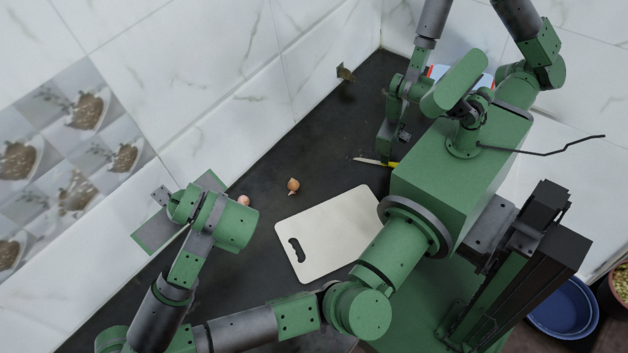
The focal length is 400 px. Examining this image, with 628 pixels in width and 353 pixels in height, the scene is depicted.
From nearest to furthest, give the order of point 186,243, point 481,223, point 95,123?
point 186,243, point 95,123, point 481,223

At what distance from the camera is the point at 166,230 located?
0.609 meters

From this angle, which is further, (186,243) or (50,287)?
(50,287)

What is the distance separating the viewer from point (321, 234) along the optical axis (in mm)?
1155

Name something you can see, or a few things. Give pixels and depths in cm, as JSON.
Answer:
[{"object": "white cutting board", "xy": [338, 237], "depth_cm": 114.4}, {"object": "round container", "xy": [605, 298], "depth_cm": 165.1}]

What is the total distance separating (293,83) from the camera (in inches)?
50.25

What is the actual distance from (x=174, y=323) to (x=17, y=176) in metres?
0.469

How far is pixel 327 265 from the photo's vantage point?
110.0 centimetres

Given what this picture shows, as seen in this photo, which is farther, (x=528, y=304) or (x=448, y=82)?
(x=528, y=304)

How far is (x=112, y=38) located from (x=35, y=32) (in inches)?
5.10

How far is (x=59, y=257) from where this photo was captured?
91.5cm

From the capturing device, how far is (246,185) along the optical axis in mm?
1282

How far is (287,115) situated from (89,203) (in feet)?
2.152

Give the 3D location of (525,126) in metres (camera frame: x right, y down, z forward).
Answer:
(0.426, -0.101, 0.814)

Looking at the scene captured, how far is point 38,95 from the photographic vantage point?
0.710 meters

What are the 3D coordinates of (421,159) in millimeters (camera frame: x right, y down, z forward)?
(212, -34, 796)

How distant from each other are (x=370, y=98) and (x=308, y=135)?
0.271 m

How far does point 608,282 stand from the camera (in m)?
1.596
